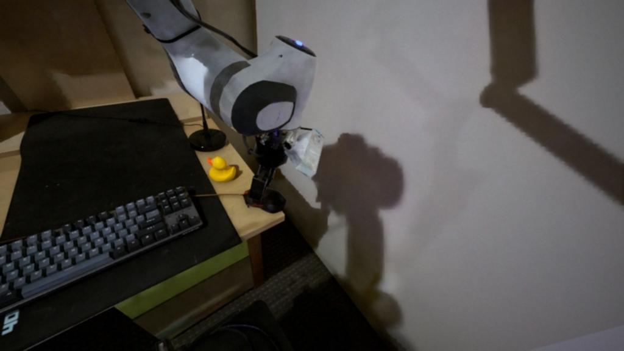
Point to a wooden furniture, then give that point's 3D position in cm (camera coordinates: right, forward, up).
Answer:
[206, 294], at (-41.9, 87.3, -47.3)

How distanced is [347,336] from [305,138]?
3.349ft

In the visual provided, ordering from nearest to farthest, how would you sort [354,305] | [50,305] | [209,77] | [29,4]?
[209,77] → [50,305] → [29,4] → [354,305]

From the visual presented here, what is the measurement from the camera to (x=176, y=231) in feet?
1.569

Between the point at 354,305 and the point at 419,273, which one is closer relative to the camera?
the point at 419,273

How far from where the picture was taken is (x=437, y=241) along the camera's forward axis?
2.030 feet

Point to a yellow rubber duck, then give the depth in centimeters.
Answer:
(220, 165), 60.9 centimeters

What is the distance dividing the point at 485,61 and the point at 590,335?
1.992ft

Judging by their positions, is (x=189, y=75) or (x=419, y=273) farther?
(x=419, y=273)

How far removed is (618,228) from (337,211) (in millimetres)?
739

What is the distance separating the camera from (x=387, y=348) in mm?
1013

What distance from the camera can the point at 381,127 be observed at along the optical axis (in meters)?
0.643

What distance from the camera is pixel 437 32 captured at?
45.4 cm

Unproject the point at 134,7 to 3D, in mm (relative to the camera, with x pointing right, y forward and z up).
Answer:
(-187, 231, 177)

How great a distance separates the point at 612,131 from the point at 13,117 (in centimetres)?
148.1

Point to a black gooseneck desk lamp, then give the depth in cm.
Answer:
(197, 138), 73.7 cm

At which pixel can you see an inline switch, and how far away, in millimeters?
(134, 119), 762 millimeters

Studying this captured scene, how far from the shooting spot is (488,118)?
0.433 meters

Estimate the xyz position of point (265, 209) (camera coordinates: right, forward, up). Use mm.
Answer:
(-119, 567, -88)

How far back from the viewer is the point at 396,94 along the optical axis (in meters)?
0.571

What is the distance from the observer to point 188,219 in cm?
50.6
